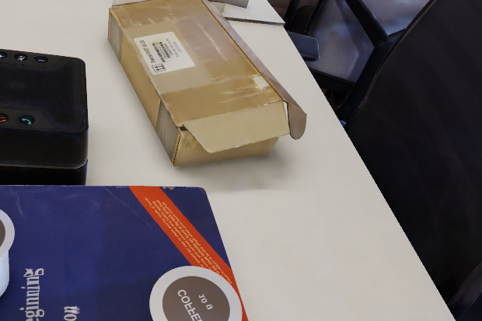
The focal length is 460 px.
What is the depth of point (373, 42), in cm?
127.6
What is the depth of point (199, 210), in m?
0.37
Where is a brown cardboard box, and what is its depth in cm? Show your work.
Location: (180, 45)
Opposite edges: (141, 103), (249, 47)
Span in the image = sqrt((249 - 141)**2 + (103 - 47)**2) = 122 px
True span ~ 14.9 cm
Depth = focal length * true span / span in the image = 460 * 14.9 / 122 = 56.2 cm
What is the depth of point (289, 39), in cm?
76.9
